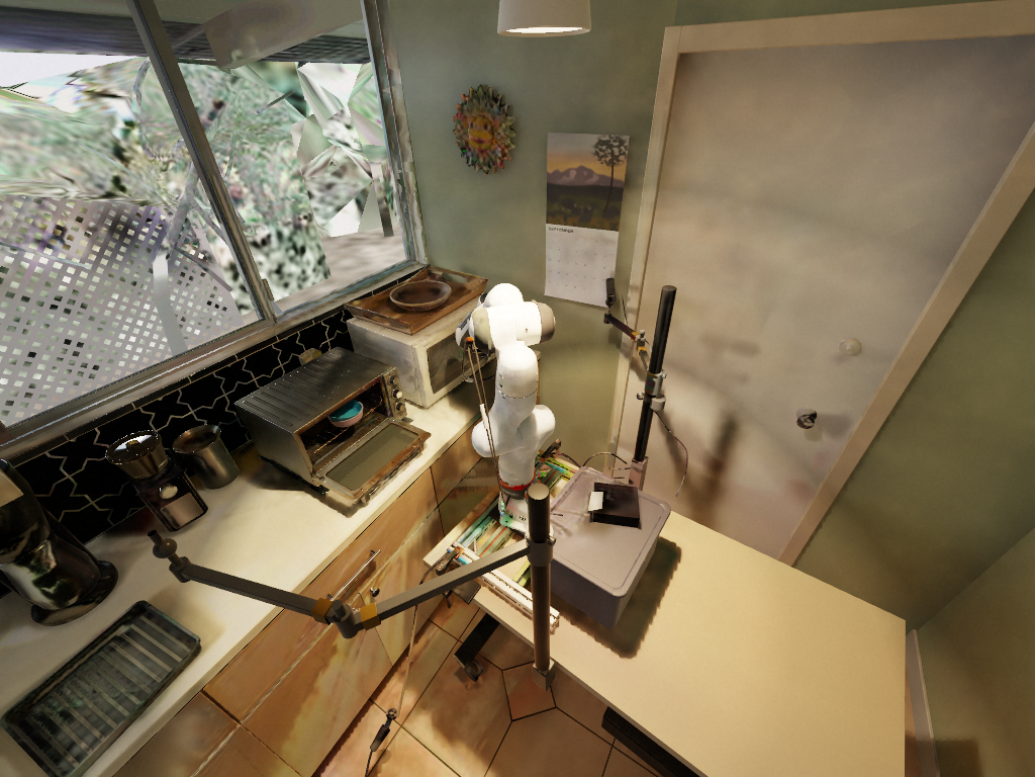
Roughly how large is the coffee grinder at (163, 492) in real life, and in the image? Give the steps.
True size: about 30.5 cm
Endpoints: (125, 436), (185, 525)
Size in pixels = sqrt((185 - 125)^2 + (525 - 436)^2) = 107 px
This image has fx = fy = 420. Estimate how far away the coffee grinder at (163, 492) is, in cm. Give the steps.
Distance from the camera = focal length * true size / size in pixels = 420 * 30.5 / 107 = 119.7 cm
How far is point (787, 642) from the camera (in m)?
1.088
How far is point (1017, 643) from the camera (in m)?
1.282
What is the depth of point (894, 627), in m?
1.106
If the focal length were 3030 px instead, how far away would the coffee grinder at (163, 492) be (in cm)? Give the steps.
Distance from the camera = focal length * true size / size in pixels = 3030 * 30.5 / 107 = 863.7 cm
